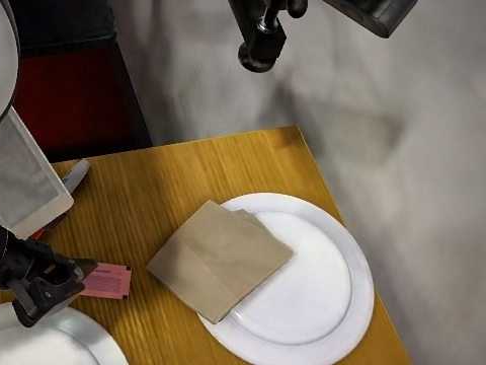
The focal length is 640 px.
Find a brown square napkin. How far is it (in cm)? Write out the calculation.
Position in the image: (236, 242)
Edge pixels: (183, 224), (254, 289)
Size in pixels = sqrt((254 - 183)^2 + (289 - 224)^2) = 96 px
True size ≈ 9.3 cm
Distance = focal length * true size / size in pixels = 640 * 9.3 / 96 = 62.0 cm
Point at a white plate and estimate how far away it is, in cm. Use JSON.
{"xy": [333, 305], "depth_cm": 60.1}
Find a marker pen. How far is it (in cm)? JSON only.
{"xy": [75, 172], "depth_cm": 64.1}
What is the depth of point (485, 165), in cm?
51.6
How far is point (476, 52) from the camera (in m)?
0.51
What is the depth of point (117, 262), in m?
0.61
